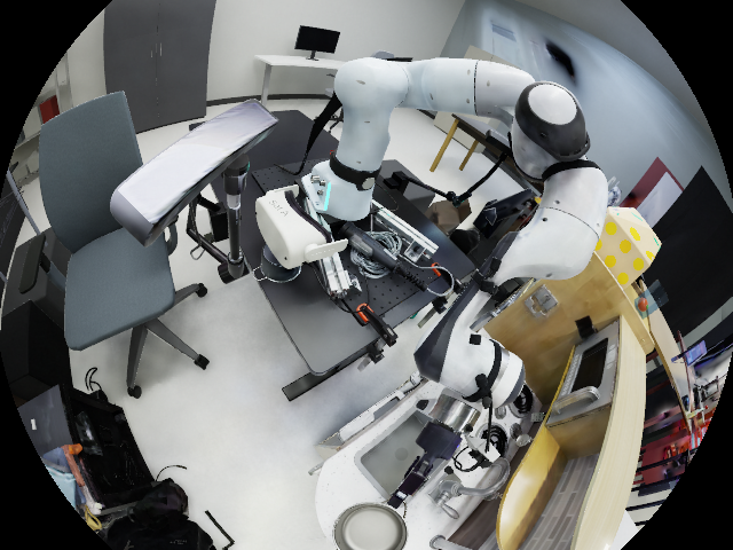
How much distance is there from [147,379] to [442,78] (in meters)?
1.47

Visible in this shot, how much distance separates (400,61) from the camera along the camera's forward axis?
0.40m

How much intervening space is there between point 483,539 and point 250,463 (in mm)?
893

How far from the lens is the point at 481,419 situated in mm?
612

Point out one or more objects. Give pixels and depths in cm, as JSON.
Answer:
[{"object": "white vr headset", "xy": [307, 242], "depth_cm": 44.2}, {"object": "black backpack", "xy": [172, 489], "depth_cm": 52.1}, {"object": "microwave door", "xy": [592, 364], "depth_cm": 41.5}]

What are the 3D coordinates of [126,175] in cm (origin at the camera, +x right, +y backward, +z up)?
(-83.7, -57.3, 34.5)

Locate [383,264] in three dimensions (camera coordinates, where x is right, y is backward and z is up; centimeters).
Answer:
(3.9, -60.8, 2.6)

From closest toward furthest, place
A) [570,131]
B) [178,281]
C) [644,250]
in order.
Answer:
[570,131]
[644,250]
[178,281]

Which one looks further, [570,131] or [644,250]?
[644,250]

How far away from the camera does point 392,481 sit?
511 mm

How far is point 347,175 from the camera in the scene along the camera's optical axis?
1.812 feet

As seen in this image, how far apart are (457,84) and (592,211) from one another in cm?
28.6

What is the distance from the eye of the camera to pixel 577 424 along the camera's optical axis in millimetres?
319

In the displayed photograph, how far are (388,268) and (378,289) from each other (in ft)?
0.18

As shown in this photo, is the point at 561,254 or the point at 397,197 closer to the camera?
the point at 561,254

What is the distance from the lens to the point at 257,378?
101.5cm

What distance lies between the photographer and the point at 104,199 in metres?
0.56

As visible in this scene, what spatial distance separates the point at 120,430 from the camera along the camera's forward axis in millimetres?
598
